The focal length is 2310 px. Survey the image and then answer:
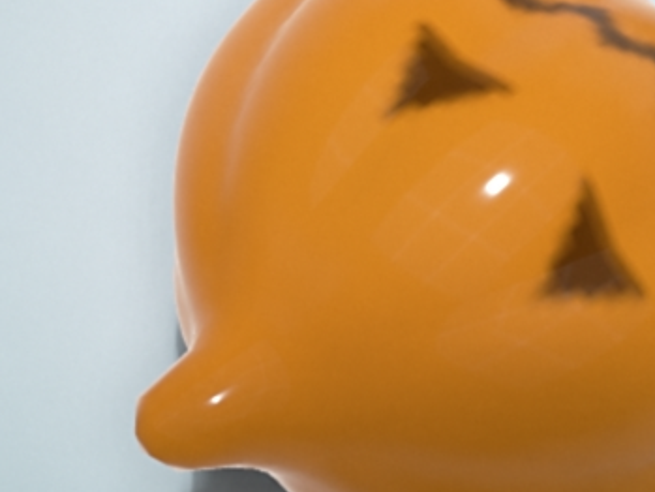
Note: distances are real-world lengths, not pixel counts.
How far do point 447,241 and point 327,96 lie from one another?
0.010 m

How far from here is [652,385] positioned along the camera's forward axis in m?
0.115

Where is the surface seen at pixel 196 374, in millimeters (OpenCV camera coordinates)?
(-7, 7, 118)

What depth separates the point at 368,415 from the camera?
11.6 centimetres

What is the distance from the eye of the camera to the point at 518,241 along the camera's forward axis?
11.3cm

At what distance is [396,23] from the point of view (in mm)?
118

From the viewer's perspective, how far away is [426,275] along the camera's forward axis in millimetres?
114

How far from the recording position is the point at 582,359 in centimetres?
11.4

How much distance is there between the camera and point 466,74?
0.117 m

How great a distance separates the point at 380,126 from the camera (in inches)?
4.57

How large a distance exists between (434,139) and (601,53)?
10 millimetres

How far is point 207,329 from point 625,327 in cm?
2.2

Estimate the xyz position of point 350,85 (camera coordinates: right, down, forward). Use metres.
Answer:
(0.001, -0.008, 0.117)
